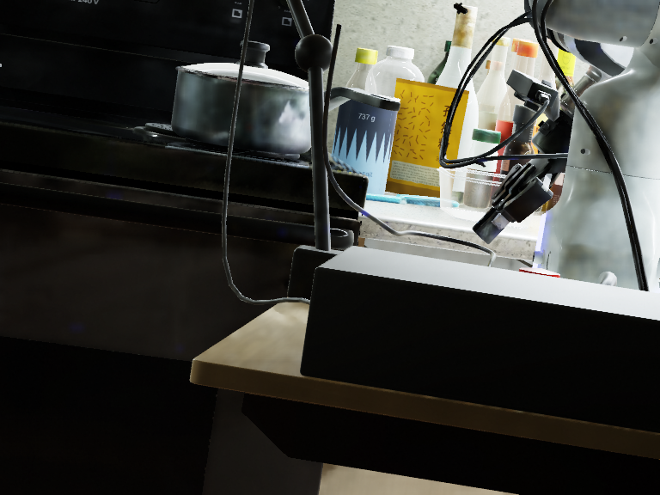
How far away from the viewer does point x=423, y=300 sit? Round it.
2.0 m
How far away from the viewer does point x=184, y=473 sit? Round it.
3.1 m
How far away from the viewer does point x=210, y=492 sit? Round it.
3.1 m
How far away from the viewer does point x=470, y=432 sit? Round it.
2.1 m
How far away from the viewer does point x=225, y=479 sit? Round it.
3.1 m
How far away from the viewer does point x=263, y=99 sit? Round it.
3.2 m
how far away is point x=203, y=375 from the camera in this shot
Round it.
2.0 m
